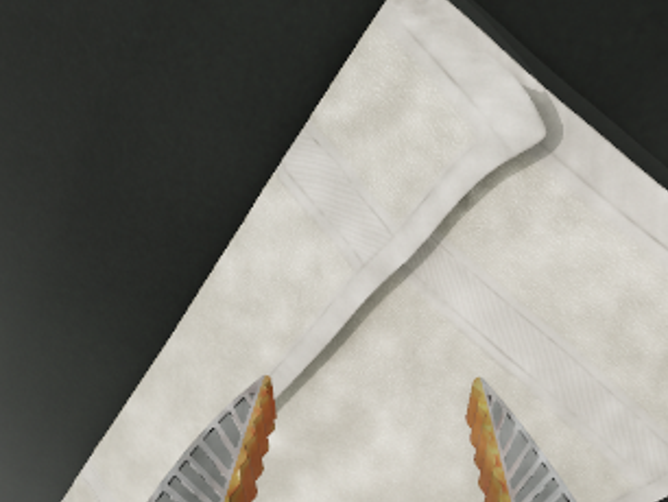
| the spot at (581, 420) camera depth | 16.4 cm |
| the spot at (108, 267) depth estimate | 25.9 cm |
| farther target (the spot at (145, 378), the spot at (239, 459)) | the spot at (145, 378) |
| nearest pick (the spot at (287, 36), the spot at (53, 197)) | the spot at (287, 36) |
